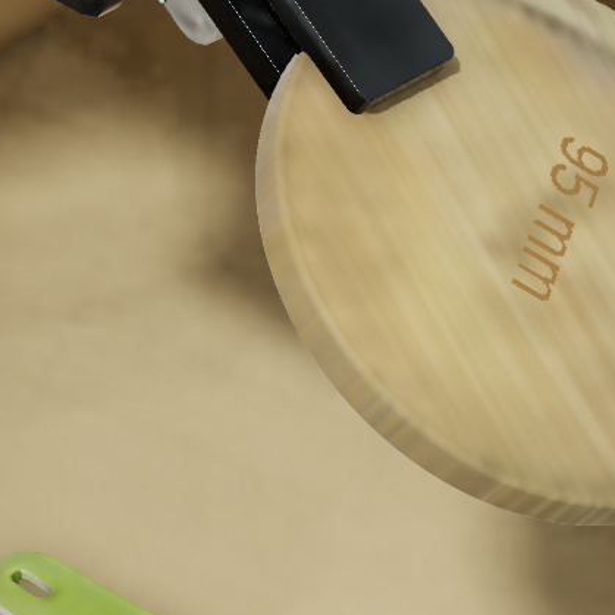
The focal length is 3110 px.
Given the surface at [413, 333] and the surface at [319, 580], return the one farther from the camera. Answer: surface at [319, 580]
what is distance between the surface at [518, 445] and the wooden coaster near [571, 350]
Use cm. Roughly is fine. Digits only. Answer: 2
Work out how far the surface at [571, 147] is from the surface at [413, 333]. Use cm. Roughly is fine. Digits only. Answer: 5
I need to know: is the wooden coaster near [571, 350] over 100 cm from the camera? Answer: no
